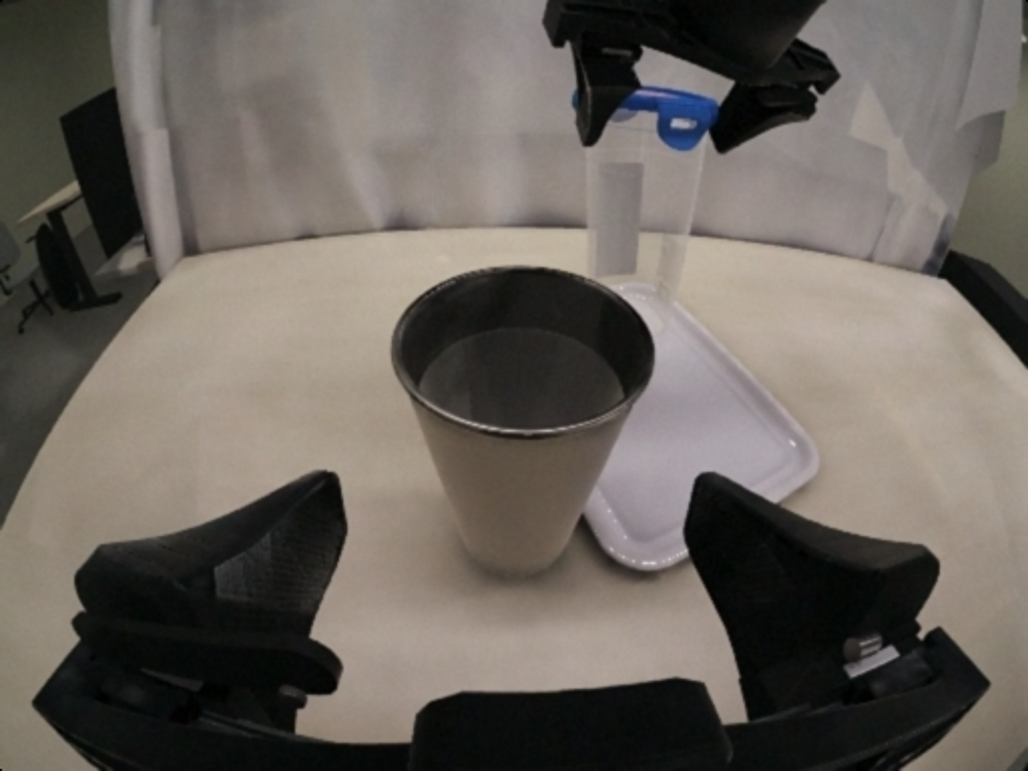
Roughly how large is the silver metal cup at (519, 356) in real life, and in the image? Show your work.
Physical size ~ 10.4 cm
Edges: (447, 499), (564, 271)
Size in the image = sqrt((564 - 447)**2 + (499 - 271)**2) = 256 px
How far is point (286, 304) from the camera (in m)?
0.42
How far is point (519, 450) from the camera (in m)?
0.12
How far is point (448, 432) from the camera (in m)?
0.13
